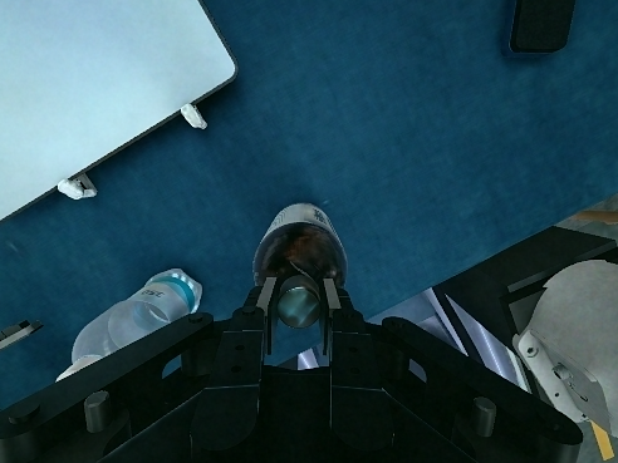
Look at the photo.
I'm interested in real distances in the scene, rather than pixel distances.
distance from the point at (245, 452) to the point at (588, 1) is roughly 47.5 cm
The point at (13, 333) is at a depth of 24.1 cm.
The estimated depth of the point at (258, 318) from the camera is 10.9 cm.
Straight-line distance, the point at (328, 137) to the point at (258, 318): 25.4 cm.
The camera is separated from the point at (588, 1) by 29.7 cm.
Between the point at (245, 452) and the point at (328, 137), the one more in the foreground is the point at (245, 452).
distance from the point at (13, 333) to the point at (461, 141) is roughly 45.8 cm
